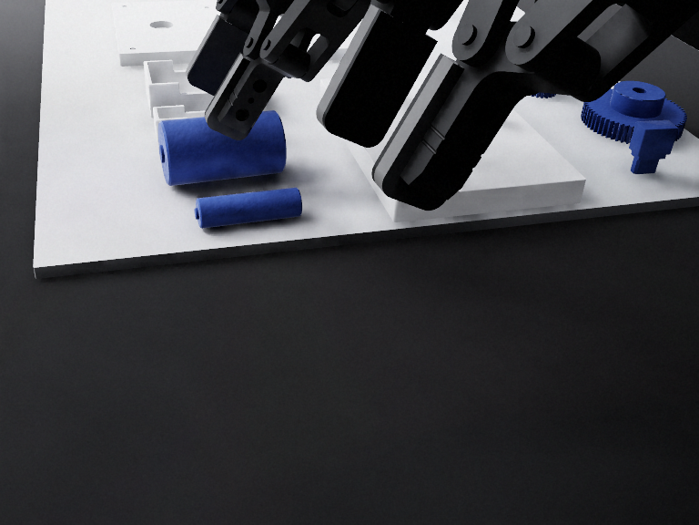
Compare point (663, 137) with point (202, 247): which one is closer to the camera?
=> Point (202, 247).
Which object lies further away from the lens, the thin blue rod at (286, 205) or point (502, 140)?
=> Point (502, 140).
Point (40, 287) or point (395, 78), farther from camera?
=> Point (40, 287).
Depth of point (345, 5) from the viewer? [centimetres]
=> 34.0 cm.
